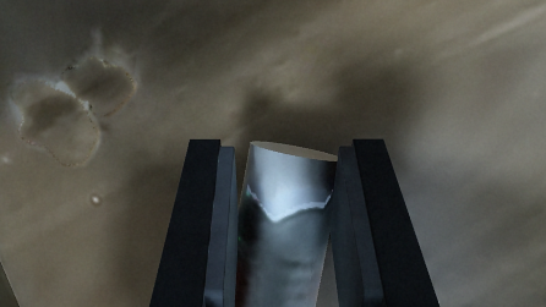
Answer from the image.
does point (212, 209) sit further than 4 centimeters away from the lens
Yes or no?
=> Yes.
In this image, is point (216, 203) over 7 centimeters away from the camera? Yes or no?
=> Yes.
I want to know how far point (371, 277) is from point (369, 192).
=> 1.8 centimeters.
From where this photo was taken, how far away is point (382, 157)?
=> 10.2 centimeters.
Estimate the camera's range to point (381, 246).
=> 8.5 centimeters.
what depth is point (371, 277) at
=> 8.2 centimeters.
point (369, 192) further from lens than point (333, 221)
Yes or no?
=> No.
